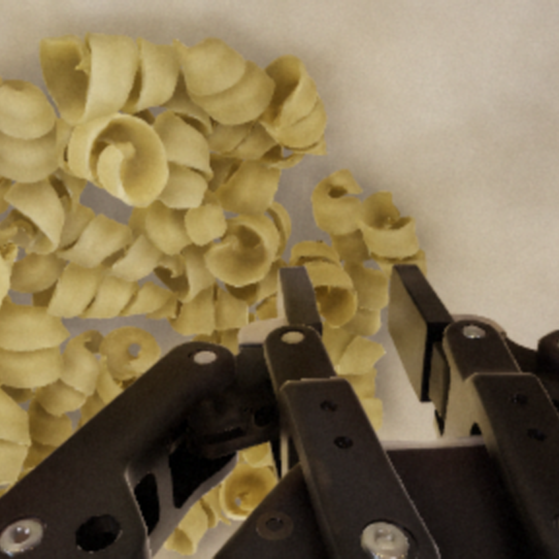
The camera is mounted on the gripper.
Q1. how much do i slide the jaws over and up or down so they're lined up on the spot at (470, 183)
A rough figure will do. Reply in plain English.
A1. Adjust 4 centimeters right and 3 centimeters up.

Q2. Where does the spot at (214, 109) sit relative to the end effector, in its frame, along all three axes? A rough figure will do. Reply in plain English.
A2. Estimate: 3 centimeters left, 5 centimeters up and 1 centimeter forward.

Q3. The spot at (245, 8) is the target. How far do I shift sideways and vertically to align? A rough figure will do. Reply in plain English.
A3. Adjust 3 centimeters left and 7 centimeters up.

